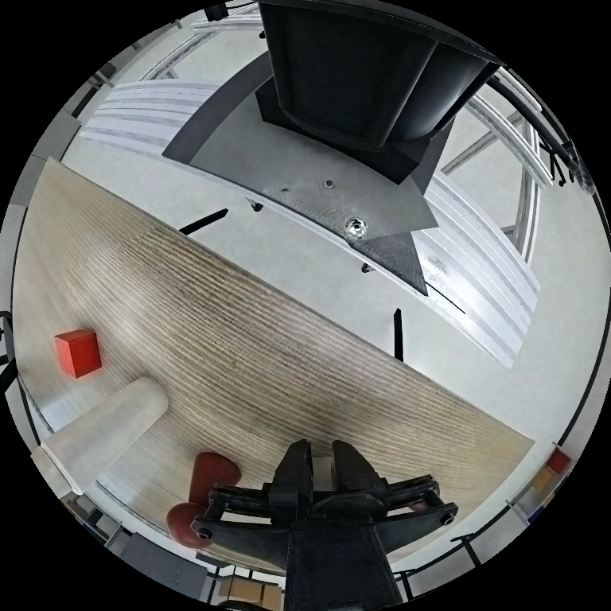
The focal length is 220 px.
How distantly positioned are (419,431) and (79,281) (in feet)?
0.938

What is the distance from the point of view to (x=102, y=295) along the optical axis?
0.109 metres

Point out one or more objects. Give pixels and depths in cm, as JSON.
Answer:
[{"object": "pale cylinder", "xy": [139, 409], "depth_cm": 8.7}, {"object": "red cube", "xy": [79, 354], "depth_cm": 9.1}]

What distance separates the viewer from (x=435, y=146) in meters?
0.093

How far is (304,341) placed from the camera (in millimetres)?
111

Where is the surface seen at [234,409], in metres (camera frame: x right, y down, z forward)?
(-0.043, 0.063, 0.115)

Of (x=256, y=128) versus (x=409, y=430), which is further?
(x=409, y=430)

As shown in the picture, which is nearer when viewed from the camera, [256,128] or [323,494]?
[323,494]

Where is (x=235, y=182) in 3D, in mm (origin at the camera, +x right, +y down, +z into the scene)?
(-37, -65, 98)

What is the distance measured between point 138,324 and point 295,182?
128 mm

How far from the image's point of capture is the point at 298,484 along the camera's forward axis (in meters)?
0.066

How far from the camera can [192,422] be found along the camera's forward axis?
0.117m

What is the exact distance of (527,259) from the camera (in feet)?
0.412

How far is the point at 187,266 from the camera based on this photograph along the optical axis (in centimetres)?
10.7

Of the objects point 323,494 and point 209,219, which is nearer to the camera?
point 323,494

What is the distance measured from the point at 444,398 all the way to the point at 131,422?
7.49 inches

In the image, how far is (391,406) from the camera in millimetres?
115

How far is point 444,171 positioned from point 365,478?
0.645 m
